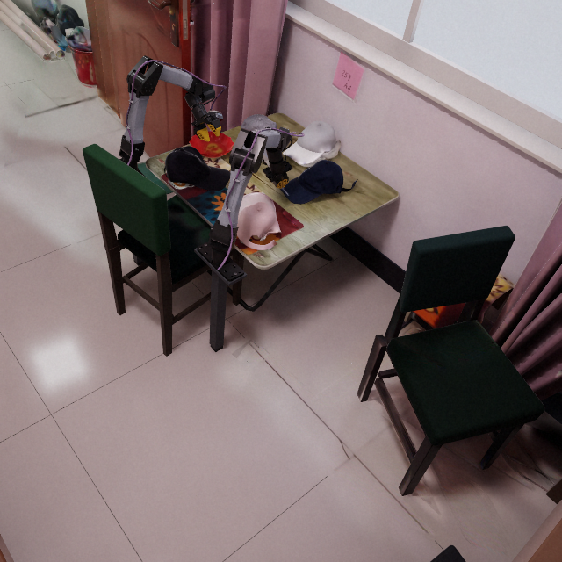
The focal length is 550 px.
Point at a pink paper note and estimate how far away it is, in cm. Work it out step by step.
Position in the image: (349, 77)
Edges: (342, 91), (353, 59)
Size in the image = sqrt((353 - 342)^2 + (91 - 59)^2) = 34 px
True size ≈ 14.6 cm
Distance from the camera = focal length * true size / size in the image = 550 * 14.6 / 34 = 236.2 cm
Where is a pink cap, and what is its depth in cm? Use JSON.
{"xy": [260, 217], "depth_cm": 202.4}
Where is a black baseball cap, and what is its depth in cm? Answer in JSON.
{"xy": [177, 168], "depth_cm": 222.0}
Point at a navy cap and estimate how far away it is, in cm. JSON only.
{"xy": [322, 173], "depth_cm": 227.2}
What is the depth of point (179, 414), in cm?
209.8
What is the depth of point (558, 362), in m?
2.058
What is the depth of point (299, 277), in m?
2.674
